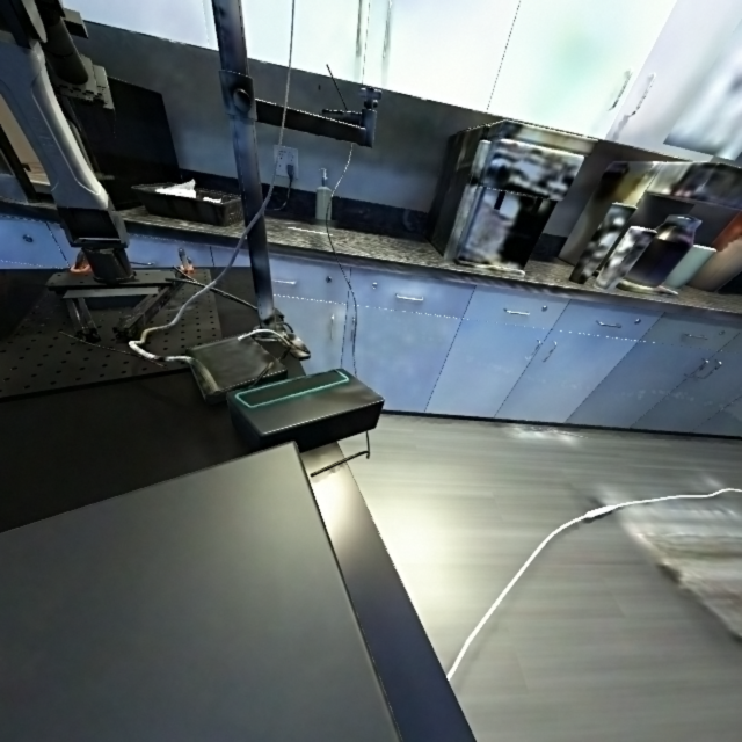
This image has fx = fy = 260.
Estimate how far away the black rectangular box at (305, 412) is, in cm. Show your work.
Real span ≈ 19.8 cm
Opposite edges: (235, 428), (382, 396)
Span in pixels = √((382 − 235)² + (428 − 396)²) = 150 px
Distance from the camera = focal length × real span ÷ span in pixels = 260 × 19.8 ÷ 150 = 34.3 cm
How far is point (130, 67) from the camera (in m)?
1.035
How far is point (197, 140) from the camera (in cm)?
117.5
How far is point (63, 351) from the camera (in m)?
0.417
